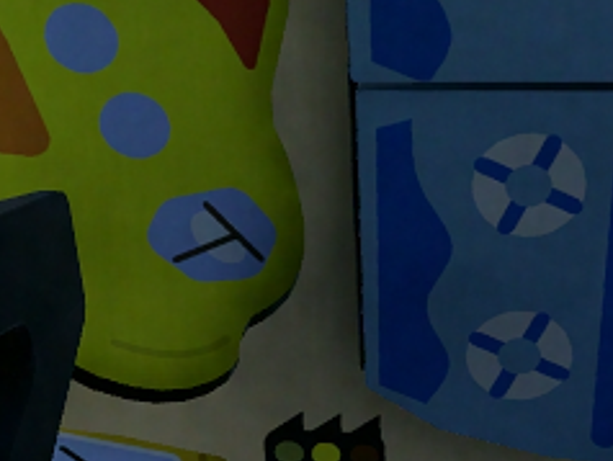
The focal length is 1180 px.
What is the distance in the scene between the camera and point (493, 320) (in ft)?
0.440

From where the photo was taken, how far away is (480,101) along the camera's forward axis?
0.121 m

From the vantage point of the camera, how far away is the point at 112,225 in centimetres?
14.3

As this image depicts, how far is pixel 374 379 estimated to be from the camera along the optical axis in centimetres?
14.0

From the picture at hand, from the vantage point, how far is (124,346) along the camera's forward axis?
0.152m

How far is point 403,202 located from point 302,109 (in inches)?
0.59

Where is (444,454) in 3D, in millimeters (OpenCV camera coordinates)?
(18, 29, 151)

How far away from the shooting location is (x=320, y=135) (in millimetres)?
131

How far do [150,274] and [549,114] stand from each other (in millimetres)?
54

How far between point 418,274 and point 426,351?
0.035ft

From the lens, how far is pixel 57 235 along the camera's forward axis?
4.40 inches

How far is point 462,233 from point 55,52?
0.049 meters

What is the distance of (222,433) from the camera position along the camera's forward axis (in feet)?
0.503

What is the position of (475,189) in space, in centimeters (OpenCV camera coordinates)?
(1.8, -0.4, 12.6)

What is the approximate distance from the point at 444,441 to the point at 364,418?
0.011 m

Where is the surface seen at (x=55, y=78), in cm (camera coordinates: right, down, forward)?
(-2.8, -1.7, 13.5)

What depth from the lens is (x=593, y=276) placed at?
0.130 metres
